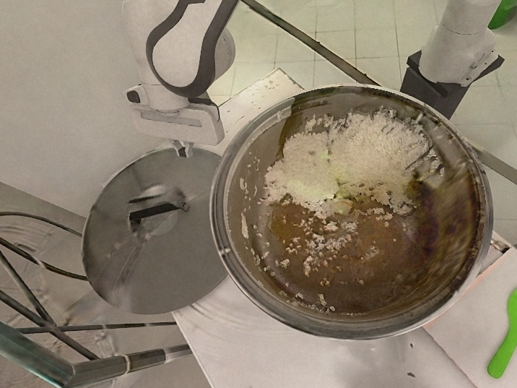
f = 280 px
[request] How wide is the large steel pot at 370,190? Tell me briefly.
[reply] Maybe 48.0 cm.
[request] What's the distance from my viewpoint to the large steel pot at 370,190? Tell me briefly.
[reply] 68.9 cm or so.
